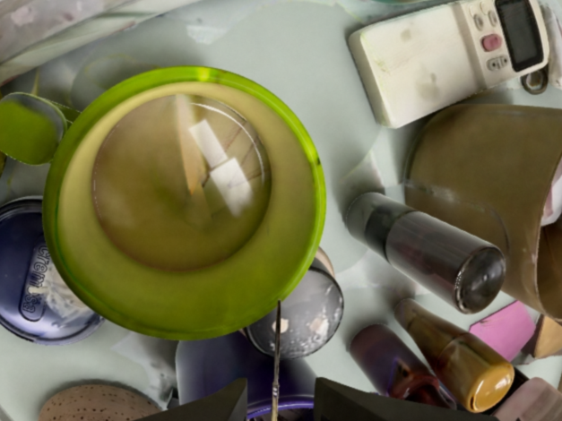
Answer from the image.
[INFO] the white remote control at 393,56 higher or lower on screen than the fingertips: Higher.
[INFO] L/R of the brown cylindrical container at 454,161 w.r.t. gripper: Right.
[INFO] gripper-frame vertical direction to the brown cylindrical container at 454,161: Up.
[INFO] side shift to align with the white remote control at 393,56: 0.07 m to the right.
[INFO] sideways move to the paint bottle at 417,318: 0.10 m to the right.
